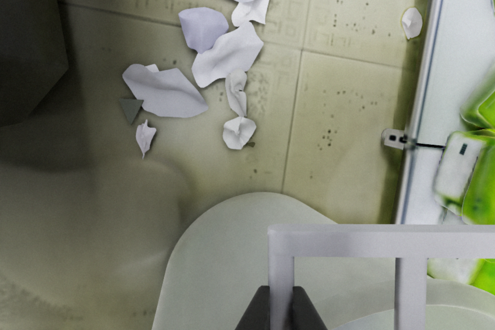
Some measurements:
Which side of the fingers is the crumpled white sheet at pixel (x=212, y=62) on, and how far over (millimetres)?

left 98

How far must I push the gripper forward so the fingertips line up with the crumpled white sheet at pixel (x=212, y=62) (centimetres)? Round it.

39

